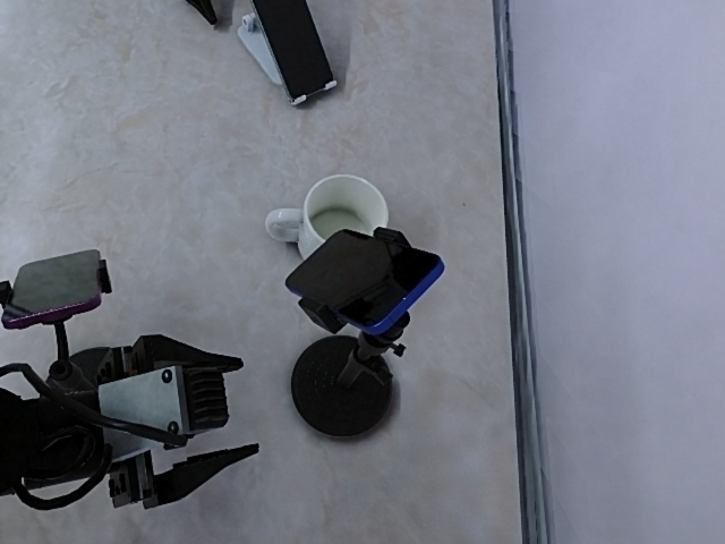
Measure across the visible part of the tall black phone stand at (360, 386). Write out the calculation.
Physical span ~ 10.6 cm
Endpoints: (344, 335), (373, 426)
Span in the image = sqrt((373 - 344)**2 + (426 - 335)**2) = 96 px
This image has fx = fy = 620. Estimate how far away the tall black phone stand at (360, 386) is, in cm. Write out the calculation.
Depth = focal length * physical span / span in the image = 620 * 10.6 / 96 = 68.5 cm
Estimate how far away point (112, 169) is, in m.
0.761
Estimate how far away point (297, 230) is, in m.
0.750
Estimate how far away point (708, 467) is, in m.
0.476
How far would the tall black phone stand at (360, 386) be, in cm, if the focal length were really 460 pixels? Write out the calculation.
Depth = focal length * physical span / span in the image = 460 * 10.6 / 96 = 50.8 cm
